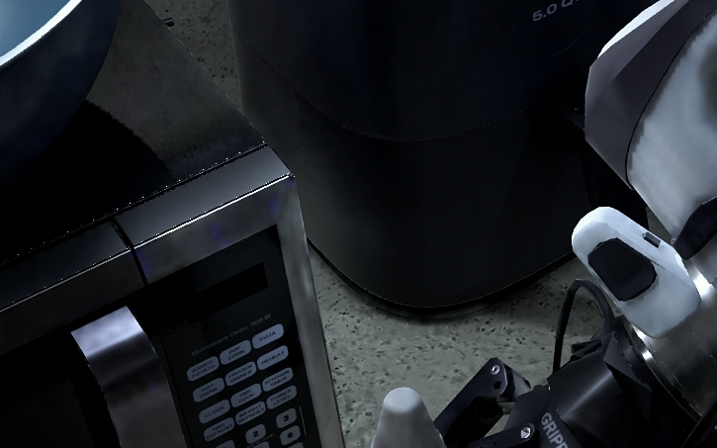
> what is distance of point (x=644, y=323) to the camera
Point (x=644, y=323) sits about 796 millimetres away.
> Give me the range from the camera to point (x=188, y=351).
Approximately 839 millimetres.
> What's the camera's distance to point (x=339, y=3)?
Depth: 958 millimetres.
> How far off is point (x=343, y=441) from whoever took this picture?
Depth: 957 millimetres.
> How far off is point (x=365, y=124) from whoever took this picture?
Roughly 1011 millimetres from the viewpoint.
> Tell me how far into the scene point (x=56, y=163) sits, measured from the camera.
Depth: 839 millimetres.
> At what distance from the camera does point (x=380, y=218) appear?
It's roughly 1060 millimetres from the lens.
